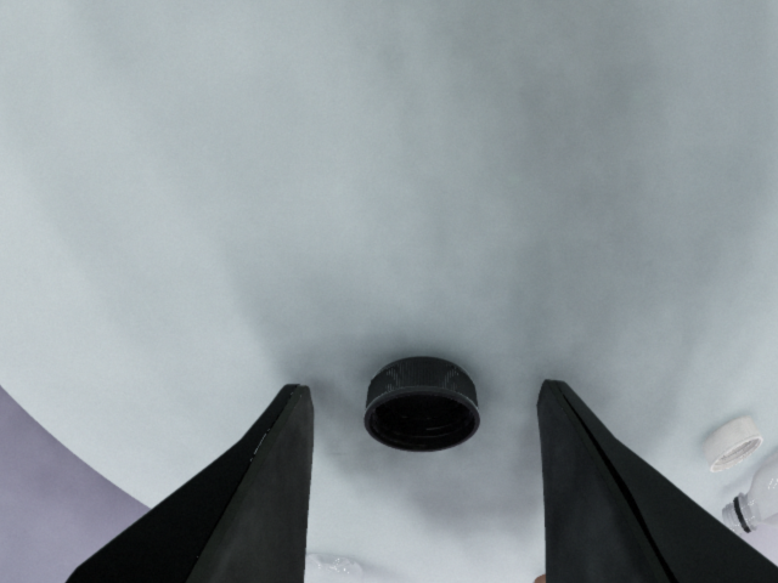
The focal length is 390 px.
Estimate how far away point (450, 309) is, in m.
0.09
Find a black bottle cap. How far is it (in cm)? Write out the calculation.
Pixel: (439, 398)
Edges: (365, 403), (477, 403)
Size in the image = 477 - 365 = 112 px
Real size ≈ 2.8 cm
Distance from the camera = focal length × real size / size in the image = 390 × 2.8 / 112 = 9.8 cm
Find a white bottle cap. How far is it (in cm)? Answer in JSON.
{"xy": [729, 434], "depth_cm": 12.8}
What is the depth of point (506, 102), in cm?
6.0
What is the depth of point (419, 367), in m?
0.09
